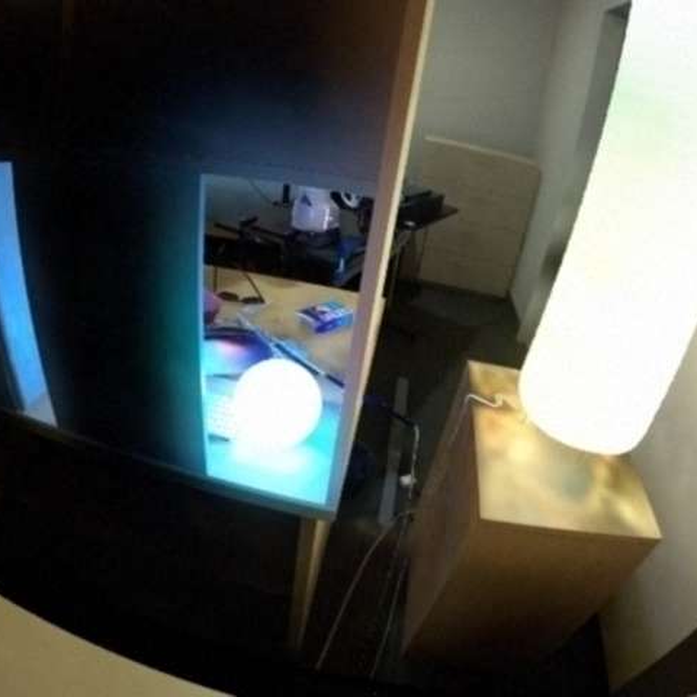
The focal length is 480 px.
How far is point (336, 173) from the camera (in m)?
0.450
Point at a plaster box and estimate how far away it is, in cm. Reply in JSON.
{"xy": [330, 318], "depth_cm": 114.8}
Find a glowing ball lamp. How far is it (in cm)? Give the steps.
Location: (279, 417)
Edges: (276, 359), (276, 448)
Span in the image = 448 - 359 = 89 px
True span ≈ 14.1 cm
Depth = focal length × true span / span in the image = 480 × 14.1 / 89 = 76.0 cm
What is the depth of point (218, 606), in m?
1.216
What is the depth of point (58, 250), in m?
0.541
